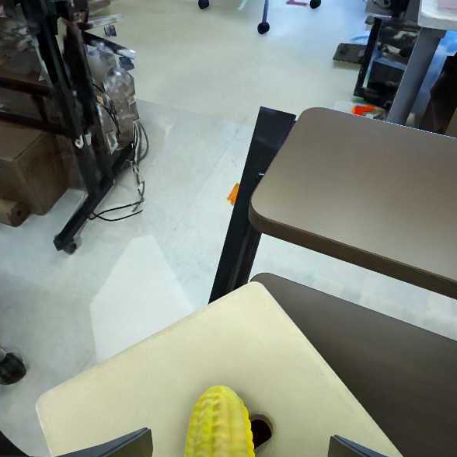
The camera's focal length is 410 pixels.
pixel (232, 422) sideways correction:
0.2 cm to the left
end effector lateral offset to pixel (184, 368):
2.9 cm to the left
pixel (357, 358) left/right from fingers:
10.4 cm to the right
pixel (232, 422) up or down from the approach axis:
down
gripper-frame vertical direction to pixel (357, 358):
down
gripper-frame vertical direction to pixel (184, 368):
down
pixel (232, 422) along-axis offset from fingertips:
2.6 cm
